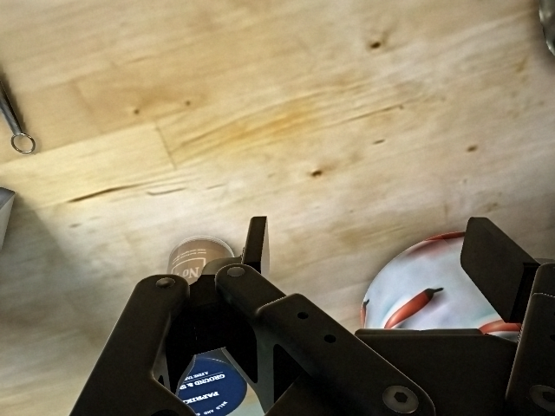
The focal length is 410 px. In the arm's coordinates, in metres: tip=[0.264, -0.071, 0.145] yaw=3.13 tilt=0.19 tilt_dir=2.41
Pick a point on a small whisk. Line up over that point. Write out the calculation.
Small whisk: pixel (15, 122)
Going straight down, the gripper lands at: (312, 139)
Gap right in the picture: about -0.165 m
Gap up in the picture: about 0.021 m
Picture right, in the arm's axes = (cos(yaw), sin(yaw)) = (cos(3.13), sin(3.13)) = (-1.000, 0.012)
Picture up, in the arm's axes = (-sin(yaw), cos(yaw)) = (-0.012, -1.000)
Move = gap right * picture right + gap up * picture up = -0.165 * (-1.000, 0.012) + 0.021 * (-0.012, -1.000) = (0.165, -0.023) m
New position = tip + move = (0.264, -0.071) + (0.165, -0.023) = (0.429, -0.094) m
Distance to move = sqrt(0.165^2 + (-0.023)^2) = 0.167 m
Lined up before the move (within 0.02 m)? 0.167 >= 0.02, so no
